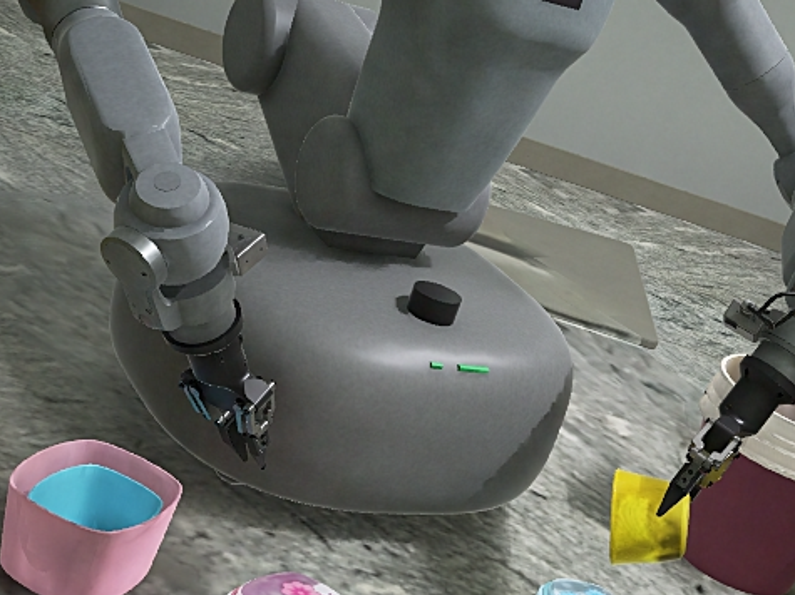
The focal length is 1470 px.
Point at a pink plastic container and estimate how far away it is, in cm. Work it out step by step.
Location: (59, 554)
Edges: (8, 492), (155, 553)
Size in the image = √((155 - 8)² + (553 - 492)²) = 159 px
True size ≈ 16.2 cm
Distance = focal length · true size / size in the image = 1470 · 16.2 / 159 = 149.8 cm
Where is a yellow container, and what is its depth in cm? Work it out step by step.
Location: (630, 495)
Edges: (647, 562), (651, 476)
Size in the image = √((651 - 647)² + (562 - 476)²) = 86 px
True size ≈ 8.9 cm
Distance = focal length · true size / size in the image = 1470 · 8.9 / 86 = 152.1 cm
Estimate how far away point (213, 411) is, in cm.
137.8
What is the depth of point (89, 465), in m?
1.540
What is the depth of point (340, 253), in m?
1.824
